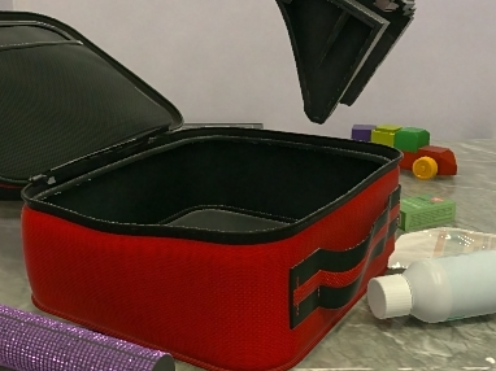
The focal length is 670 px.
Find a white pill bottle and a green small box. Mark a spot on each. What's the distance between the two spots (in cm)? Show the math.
White pill bottle: pixel (444, 286), depth ≈ 44.9 cm
Green small box: pixel (410, 210), depth ≈ 63.6 cm
Offset across the image ≈ 5.0 cm
Depth offset = 63.6 - 44.9 = 18.7 cm
Distance = √(offset across the image² + depth offset²) = √(5.0² + 18.7²) = 19.4 cm
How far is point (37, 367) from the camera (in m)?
0.39
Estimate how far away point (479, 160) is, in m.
0.88
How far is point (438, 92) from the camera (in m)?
1.04
